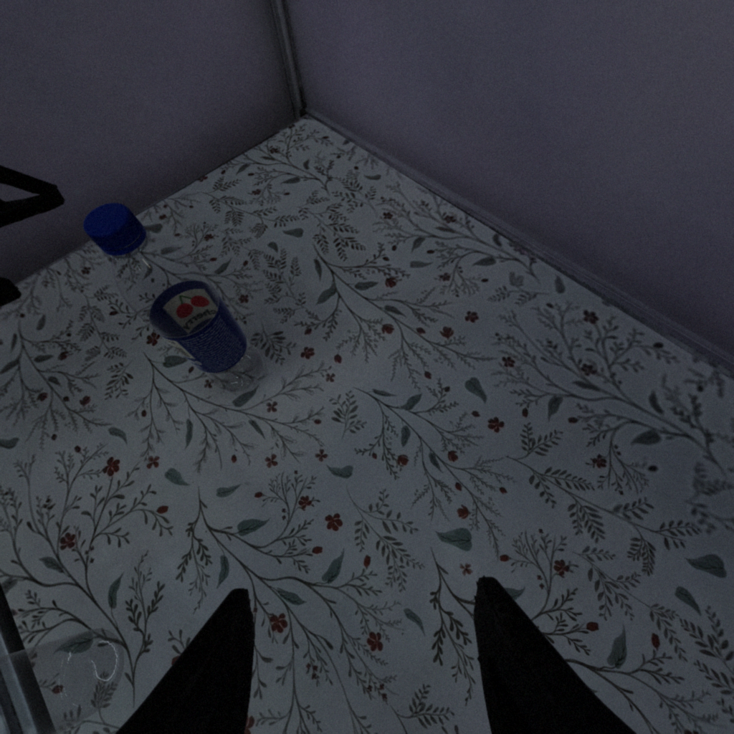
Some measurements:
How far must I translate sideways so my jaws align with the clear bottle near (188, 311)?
left by 13.5 cm
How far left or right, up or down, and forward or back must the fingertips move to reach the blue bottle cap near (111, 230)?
left by 15.3 cm; up by 8.4 cm; forward by 18.0 cm
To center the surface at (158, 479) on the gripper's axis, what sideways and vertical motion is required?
left by 22.0 cm; down by 16.9 cm
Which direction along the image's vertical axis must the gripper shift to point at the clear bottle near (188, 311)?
up
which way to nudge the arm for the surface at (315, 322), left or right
left
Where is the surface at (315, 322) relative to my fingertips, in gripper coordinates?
left by 5.7 cm; down by 2.9 cm; forward by 39.7 cm
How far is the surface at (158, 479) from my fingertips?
38.2 cm
